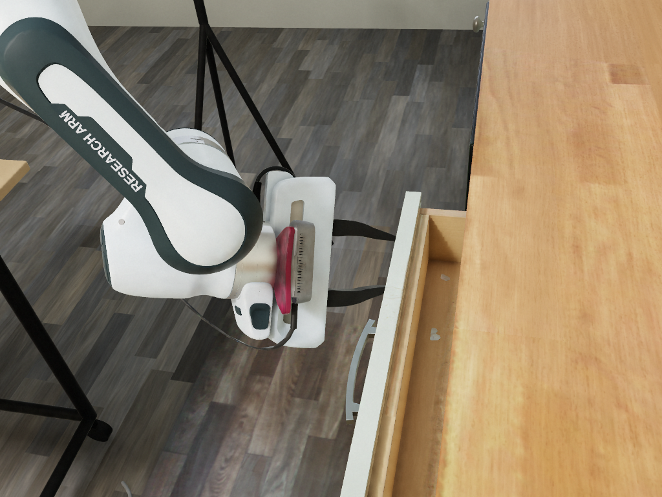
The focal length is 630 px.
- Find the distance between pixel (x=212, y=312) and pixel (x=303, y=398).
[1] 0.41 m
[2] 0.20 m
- [1]
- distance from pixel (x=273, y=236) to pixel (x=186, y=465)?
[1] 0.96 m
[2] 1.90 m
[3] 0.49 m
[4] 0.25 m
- [1]
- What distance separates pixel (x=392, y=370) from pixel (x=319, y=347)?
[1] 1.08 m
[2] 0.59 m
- [1]
